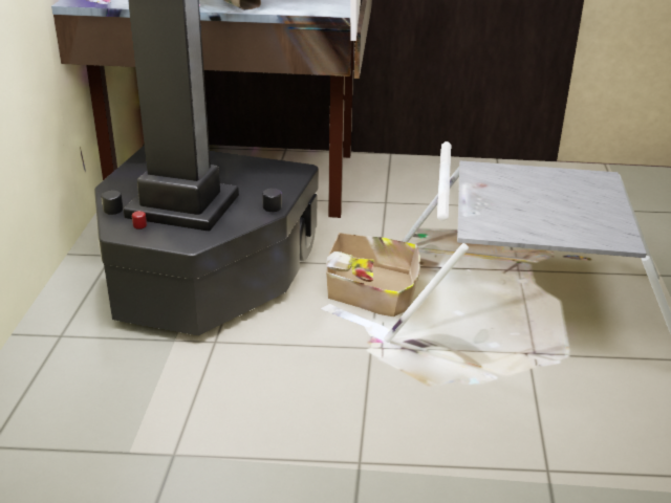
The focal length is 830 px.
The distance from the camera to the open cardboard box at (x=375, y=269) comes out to 8 feet.
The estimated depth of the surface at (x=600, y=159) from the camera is 11 feet.
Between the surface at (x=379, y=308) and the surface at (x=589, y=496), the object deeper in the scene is the surface at (x=379, y=308).
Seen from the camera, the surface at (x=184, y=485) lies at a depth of 6 feet.
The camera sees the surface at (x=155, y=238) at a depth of 7 feet.
